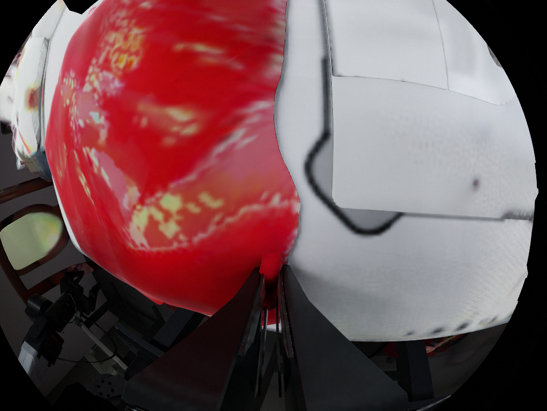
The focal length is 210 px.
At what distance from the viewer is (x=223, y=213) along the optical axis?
0.083m

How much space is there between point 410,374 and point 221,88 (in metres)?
0.424

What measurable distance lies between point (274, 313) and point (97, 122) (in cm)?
15.3

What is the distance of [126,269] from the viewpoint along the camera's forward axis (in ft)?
0.375

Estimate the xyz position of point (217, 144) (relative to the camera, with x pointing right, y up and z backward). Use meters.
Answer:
(-0.021, 0.023, -0.073)

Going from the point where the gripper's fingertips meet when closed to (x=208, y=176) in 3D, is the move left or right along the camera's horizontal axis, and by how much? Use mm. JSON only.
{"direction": "left", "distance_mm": 24}

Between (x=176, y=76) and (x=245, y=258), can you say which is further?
(x=245, y=258)

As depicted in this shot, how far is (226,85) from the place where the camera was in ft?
0.212

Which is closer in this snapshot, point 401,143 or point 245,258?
point 401,143

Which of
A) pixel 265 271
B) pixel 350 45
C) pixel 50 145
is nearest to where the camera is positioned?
pixel 350 45

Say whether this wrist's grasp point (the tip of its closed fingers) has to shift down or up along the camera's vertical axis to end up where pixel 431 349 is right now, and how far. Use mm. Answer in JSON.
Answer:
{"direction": "down", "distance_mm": 543}

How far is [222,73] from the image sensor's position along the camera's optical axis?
0.063 metres

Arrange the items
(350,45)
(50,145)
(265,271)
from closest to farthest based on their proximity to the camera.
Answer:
1. (350,45)
2. (265,271)
3. (50,145)

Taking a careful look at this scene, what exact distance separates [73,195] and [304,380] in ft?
0.636

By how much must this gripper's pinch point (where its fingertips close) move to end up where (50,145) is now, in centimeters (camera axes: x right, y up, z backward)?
(-21.6, 9.2, -1.0)

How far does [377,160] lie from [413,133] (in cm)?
1.9

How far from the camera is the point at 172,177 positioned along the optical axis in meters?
0.076

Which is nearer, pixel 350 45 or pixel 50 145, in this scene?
pixel 350 45

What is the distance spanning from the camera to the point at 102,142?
0.082 m

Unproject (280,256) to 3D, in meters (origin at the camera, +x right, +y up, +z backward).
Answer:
(0.003, -0.023, -0.091)

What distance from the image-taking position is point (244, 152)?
7.6 cm

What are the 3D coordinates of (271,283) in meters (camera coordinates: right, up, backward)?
(-0.001, -0.034, -0.085)

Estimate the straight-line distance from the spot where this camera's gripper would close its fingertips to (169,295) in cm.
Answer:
6.9

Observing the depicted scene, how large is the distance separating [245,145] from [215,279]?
64 mm

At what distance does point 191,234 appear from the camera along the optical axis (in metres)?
0.086

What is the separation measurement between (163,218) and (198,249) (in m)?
0.022

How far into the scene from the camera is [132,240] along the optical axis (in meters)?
0.101
